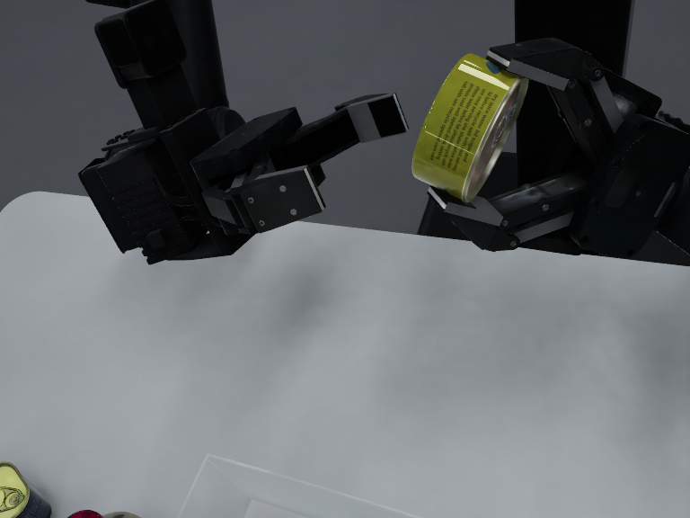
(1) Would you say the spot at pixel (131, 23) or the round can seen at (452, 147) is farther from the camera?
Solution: the spot at pixel (131, 23)
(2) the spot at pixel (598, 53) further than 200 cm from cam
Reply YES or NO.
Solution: NO
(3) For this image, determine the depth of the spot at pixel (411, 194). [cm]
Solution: 186.5 cm
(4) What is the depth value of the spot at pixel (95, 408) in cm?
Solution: 69.2 cm
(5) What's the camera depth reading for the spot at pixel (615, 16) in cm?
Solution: 95.0 cm
